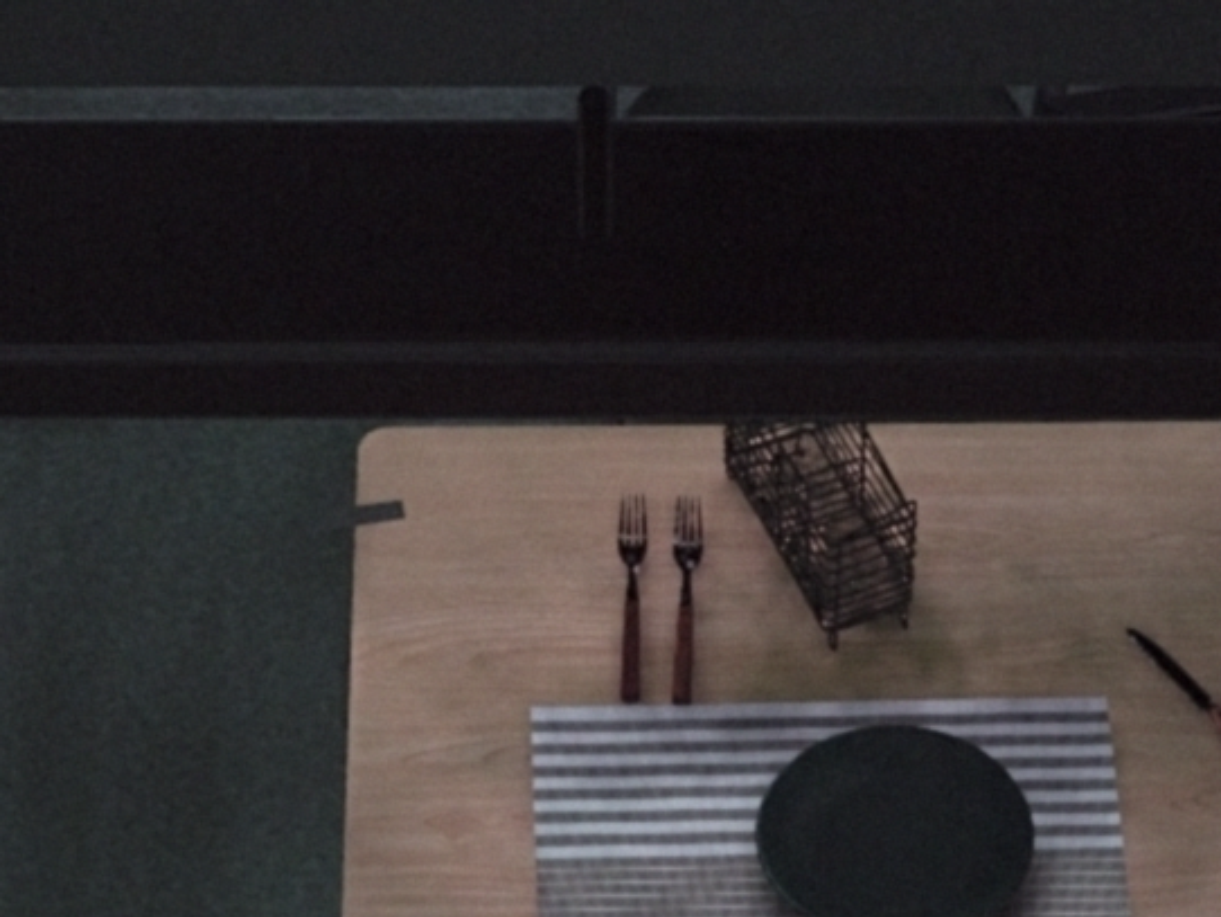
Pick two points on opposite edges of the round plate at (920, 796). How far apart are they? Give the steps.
True span ~ 21.2 cm
Opposite edges: (755, 835), (1034, 835)
Apparent span = 1034 - 755 = 279 px
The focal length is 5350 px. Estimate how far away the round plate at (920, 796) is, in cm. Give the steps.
Distance from the camera = focal length * true span / apparent span = 5350 * 21.2 / 279 = 406.5 cm
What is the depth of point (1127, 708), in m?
4.191
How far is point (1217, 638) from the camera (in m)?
4.240
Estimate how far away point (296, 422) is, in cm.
520.8
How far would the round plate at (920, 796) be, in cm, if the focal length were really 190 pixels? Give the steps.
Distance from the camera = focal length * true span / apparent span = 190 * 21.2 / 279 = 14.4 cm
